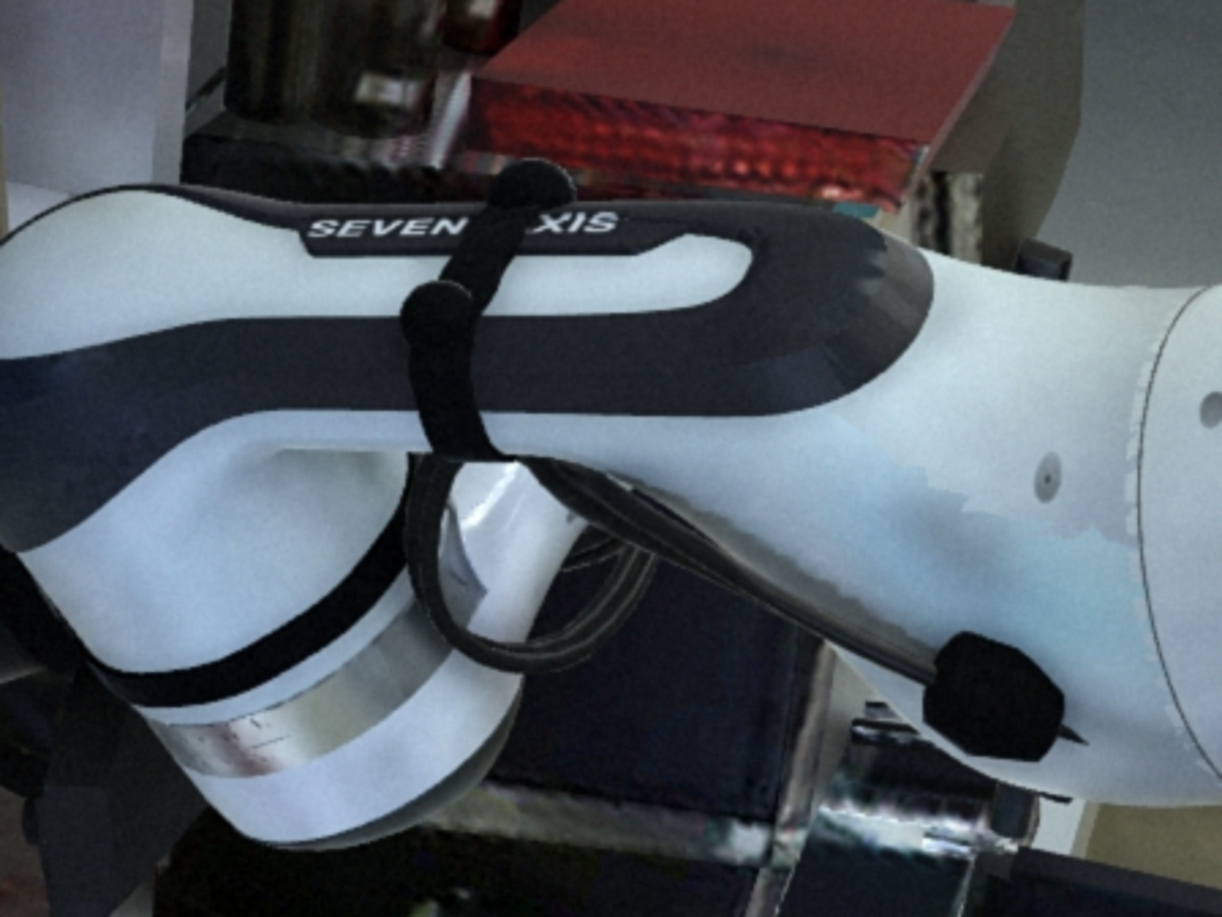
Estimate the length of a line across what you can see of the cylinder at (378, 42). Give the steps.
True size ≈ 6.4 cm
Opposite edges: (318, 36), (440, 50)
Size in pixels = sqrt((440 - 318)^2 + (50 - 36)^2) = 123 px
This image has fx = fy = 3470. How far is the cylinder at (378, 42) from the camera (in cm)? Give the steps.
Distance from the camera = focal length * true size / size in pixels = 3470 * 6.4 / 123 = 180.6 cm
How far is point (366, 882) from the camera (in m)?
1.950
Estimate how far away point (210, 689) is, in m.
0.843
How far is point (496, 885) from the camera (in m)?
1.924
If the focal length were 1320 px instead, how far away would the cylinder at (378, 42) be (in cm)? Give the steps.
Distance from the camera = focal length * true size / size in pixels = 1320 * 6.4 / 123 = 68.7 cm
